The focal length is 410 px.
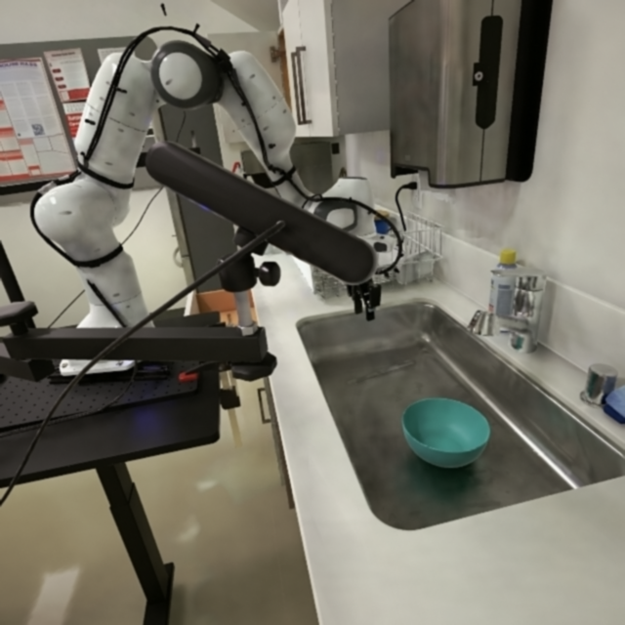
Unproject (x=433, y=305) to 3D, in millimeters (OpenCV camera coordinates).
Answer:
(360, -22, 1232)

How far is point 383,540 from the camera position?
539 millimetres

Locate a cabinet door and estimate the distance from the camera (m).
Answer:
(313, 16), 1.214 m

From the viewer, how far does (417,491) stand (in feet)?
2.551

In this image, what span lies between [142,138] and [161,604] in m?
1.310

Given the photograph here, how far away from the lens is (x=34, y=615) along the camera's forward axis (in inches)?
52.87

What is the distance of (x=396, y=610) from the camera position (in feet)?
1.510

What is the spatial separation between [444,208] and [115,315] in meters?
0.992

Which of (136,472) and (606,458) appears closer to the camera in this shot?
(606,458)

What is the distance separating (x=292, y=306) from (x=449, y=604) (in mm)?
919

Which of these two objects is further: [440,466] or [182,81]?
[440,466]

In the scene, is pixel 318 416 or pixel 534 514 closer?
pixel 534 514

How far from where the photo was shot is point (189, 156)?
0.273 meters

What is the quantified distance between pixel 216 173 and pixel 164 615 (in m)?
1.421

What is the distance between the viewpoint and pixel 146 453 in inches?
29.15

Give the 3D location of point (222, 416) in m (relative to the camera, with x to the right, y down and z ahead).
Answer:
(-0.484, 0.557, 2.210)

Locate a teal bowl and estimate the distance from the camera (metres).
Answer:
[446,432], 0.903 metres

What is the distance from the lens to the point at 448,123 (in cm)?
85.5

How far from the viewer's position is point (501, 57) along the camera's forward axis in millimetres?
814
